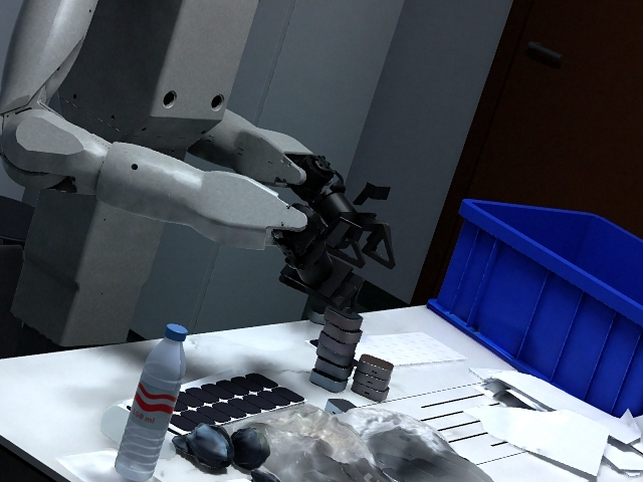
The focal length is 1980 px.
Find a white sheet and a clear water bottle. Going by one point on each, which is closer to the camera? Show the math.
White sheet: pixel (589, 411), depth ≈ 352.8 cm
Clear water bottle: pixel (144, 415), depth ≈ 269.1 cm
Compare the depths: 269.1 < 352.8
Answer: clear water bottle
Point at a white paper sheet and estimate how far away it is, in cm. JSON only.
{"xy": [509, 424], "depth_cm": 338.5}
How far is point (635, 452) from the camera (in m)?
3.456
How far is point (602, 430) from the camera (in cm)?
339.3
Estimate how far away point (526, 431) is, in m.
3.364
